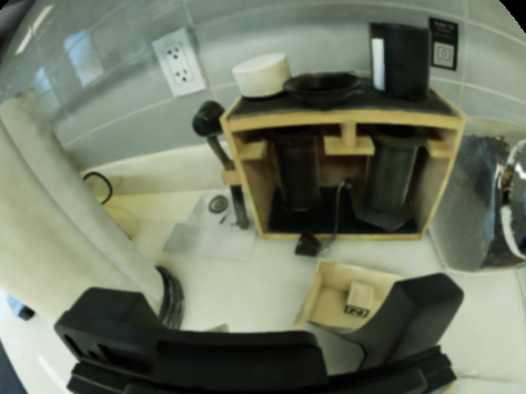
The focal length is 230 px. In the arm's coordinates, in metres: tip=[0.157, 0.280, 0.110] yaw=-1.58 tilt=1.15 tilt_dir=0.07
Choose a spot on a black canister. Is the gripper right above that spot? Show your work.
Black canister: pixel (412, 63)
Spot straight below the gripper: (284, 352)
Error right in the picture ≈ 0.174 m
Error up in the picture ≈ 0.155 m
Picture right, in the arm's axes = (cos(yaw), sin(yaw)) = (cos(-1.58), sin(-1.58)) = (-0.009, -1.000)
Picture up, in the arm's axes = (-sin(yaw), cos(yaw)) = (1.000, -0.009)
Move = error right · picture right + error up · picture up = 0.174 · (-0.009, -1.000) + 0.155 · (1.000, -0.009) = (0.153, -0.175) m
Target = tip + move = (0.157, 0.280) + (0.153, -0.175) = (0.310, 0.105) m
Length of the move = √(0.153² + (-0.175)²) = 0.232 m
Lined up (within 0.02 m)? 0.232 ≥ 0.02, so no
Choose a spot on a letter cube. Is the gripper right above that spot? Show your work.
Letter cube: pixel (364, 303)
Spot straight below the gripper: (284, 352)
Error right in the picture ≈ 0.096 m
Error up in the picture ≈ 0.033 m
Picture right, in the arm's axes = (cos(yaw), sin(yaw)) = (cos(-1.58), sin(-1.58)) = (-0.009, -1.000)
Picture up, in the arm's axes = (-sin(yaw), cos(yaw)) = (1.000, -0.009)
Move = error right · picture right + error up · picture up = 0.096 · (-0.009, -1.000) + 0.033 · (1.000, -0.009) = (0.032, -0.096) m
Target = tip + move = (0.157, 0.280) + (0.032, -0.096) = (0.189, 0.184) m
Length of the move = √(0.032² + (-0.096)²) = 0.101 m
Lined up (within 0.02 m)? 0.101 ≥ 0.02, so no
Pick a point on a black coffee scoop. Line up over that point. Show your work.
Black coffee scoop: pixel (206, 114)
Spot straight below the gripper: (284, 352)
Error right in the picture ≈ -0.039 m
Error up in the picture ≈ 0.189 m
Picture right, in the arm's axes = (cos(yaw), sin(yaw)) = (cos(-1.58), sin(-1.58)) = (-0.009, -1.000)
Picture up, in the arm's axes = (-sin(yaw), cos(yaw)) = (1.000, -0.009)
Move = error right · picture right + error up · picture up = -0.039 · (-0.009, -1.000) + 0.189 · (1.000, -0.009) = (0.189, 0.037) m
Target = tip + move = (0.157, 0.280) + (0.189, 0.037) = (0.346, 0.317) m
Length of the move = √(0.189² + 0.037²) = 0.193 m
Lined up already (within 0.02 m)? 0.193 ≥ 0.02, so no
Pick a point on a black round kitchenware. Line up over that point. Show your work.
Black round kitchenware: pixel (329, 84)
Spot straight below the gripper: (284, 352)
Error right in the picture ≈ 0.097 m
Error up in the picture ≈ 0.200 m
Picture right, in the arm's axes = (cos(yaw), sin(yaw)) = (cos(-1.58), sin(-1.58)) = (-0.009, -1.000)
Picture up, in the arm's axes = (-sin(yaw), cos(yaw)) = (1.000, -0.009)
Move = error right · picture right + error up · picture up = 0.097 · (-0.009, -1.000) + 0.200 · (1.000, -0.009) = (0.199, -0.099) m
Target = tip + move = (0.157, 0.280) + (0.199, -0.099) = (0.356, 0.181) m
Length of the move = √(0.199² + (-0.099)²) = 0.222 m
Lined up already (within 0.02 m)? 0.222 ≥ 0.02, so no
